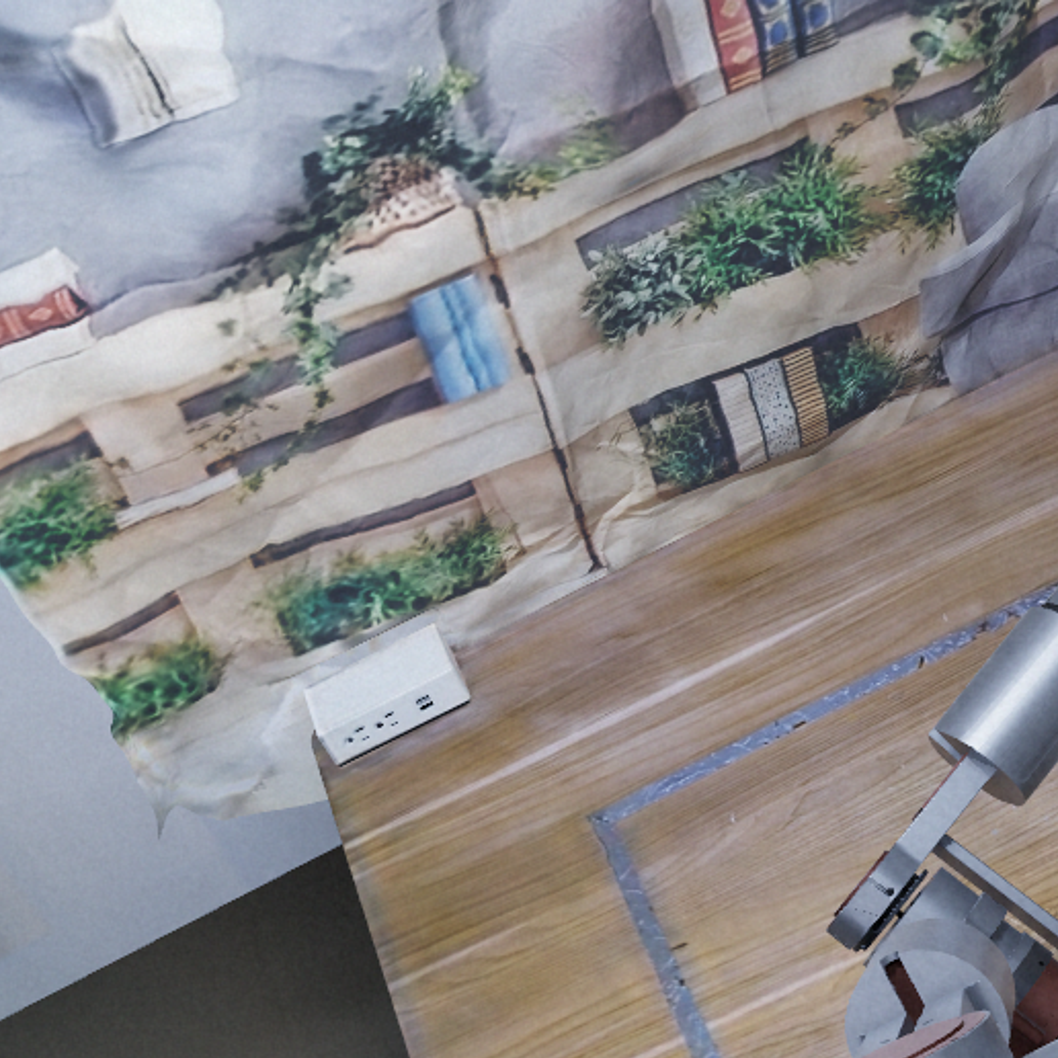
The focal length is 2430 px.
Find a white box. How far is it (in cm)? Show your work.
Pixel: (349, 716)
Opposite edges: (315, 730), (455, 661)
Apparent size = sqrt((455 - 315)^2 + (730 - 661)^2) = 156 px
Actual size ≈ 14.2 cm
Depth = focal length * actual size / apparent size = 2430 * 14.2 / 156 = 221.2 cm
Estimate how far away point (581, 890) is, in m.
2.009
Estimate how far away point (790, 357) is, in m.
2.126
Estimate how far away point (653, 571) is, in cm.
223.4
